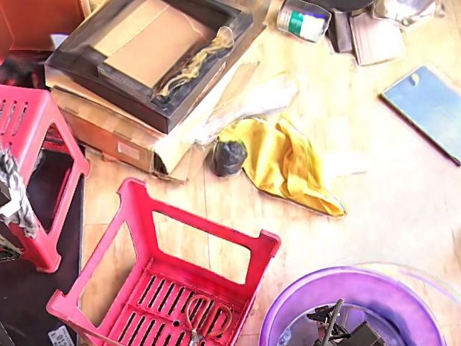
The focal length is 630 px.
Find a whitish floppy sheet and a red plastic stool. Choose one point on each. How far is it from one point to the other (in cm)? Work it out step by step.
Whitish floppy sheet: pixel (277, 92), depth ≈ 165.7 cm
Red plastic stool: pixel (142, 210), depth ≈ 131.8 cm
Offset in the image plane ≈ 45.5 cm
Depth offset = 165.7 - 131.8 = 33.9 cm
Distance = sqrt(offset in the image plane^2 + depth offset^2) = sqrt(45.5^2 + 33.9^2) = 56.7 cm
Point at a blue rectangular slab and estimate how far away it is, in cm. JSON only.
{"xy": [454, 121], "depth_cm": 167.9}
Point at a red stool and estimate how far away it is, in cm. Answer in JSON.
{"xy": [43, 245], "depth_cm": 139.0}
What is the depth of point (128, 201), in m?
1.27
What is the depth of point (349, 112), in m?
1.70
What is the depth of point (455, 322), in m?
1.46
